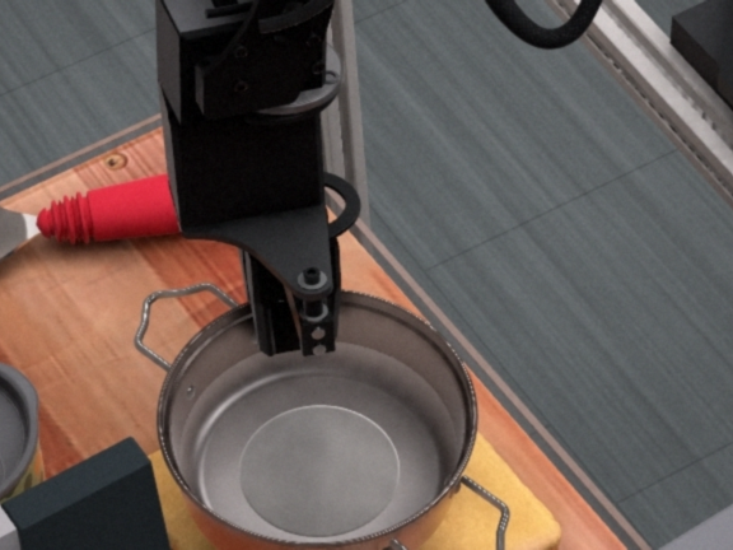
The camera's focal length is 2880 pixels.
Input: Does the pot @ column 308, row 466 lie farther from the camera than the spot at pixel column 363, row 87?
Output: No
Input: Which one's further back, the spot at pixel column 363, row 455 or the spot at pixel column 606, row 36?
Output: The spot at pixel column 606, row 36 lies farther out.
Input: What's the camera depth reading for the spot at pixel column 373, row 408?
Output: 0.97 m, roughly.
